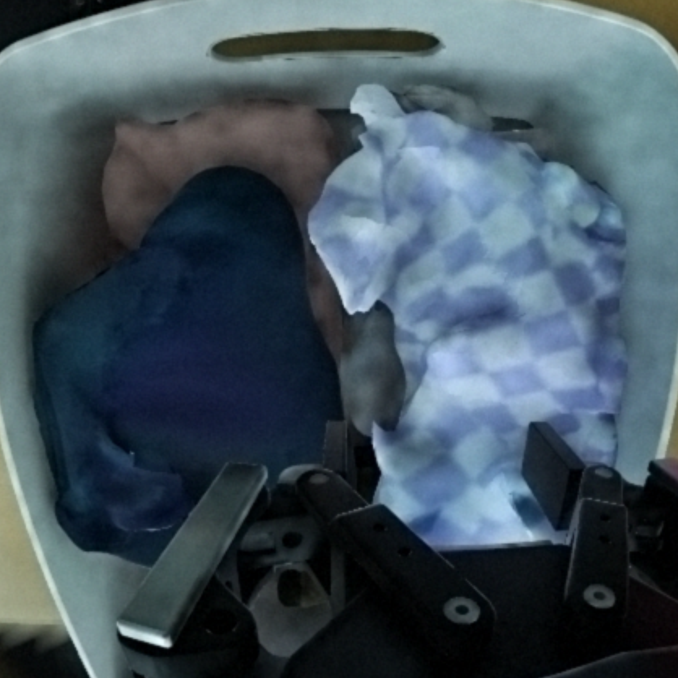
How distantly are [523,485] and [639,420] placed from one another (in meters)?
0.061

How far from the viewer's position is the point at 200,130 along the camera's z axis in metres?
0.227

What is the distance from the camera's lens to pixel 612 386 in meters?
0.199

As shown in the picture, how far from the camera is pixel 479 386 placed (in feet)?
0.664

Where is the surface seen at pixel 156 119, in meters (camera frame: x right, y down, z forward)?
(-0.116, -0.145, 0.278)

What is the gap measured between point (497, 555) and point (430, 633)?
1.21 inches

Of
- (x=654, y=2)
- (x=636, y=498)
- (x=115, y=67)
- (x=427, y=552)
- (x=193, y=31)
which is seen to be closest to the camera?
(x=427, y=552)

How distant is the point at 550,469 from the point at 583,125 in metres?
0.190

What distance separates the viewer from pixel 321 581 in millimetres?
109

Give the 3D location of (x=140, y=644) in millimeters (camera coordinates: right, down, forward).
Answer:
(-32, 48, 62)

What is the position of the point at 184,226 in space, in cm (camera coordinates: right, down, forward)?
(-6.2, -4.6, 18.4)

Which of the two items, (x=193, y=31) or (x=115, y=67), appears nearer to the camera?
(x=193, y=31)

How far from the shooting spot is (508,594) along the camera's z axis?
0.077m

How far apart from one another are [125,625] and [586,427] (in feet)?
0.691

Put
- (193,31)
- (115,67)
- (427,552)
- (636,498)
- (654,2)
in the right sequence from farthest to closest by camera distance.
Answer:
(654,2) > (115,67) > (193,31) > (636,498) > (427,552)

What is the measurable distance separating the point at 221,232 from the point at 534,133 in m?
0.170

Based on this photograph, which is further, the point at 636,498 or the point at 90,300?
the point at 90,300

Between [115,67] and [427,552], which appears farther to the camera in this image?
[115,67]

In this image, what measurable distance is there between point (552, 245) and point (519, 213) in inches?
0.79

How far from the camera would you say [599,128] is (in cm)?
20.7

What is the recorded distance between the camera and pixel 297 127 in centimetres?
23.5

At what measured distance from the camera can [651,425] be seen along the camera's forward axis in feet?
0.577

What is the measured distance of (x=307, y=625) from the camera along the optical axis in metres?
0.320
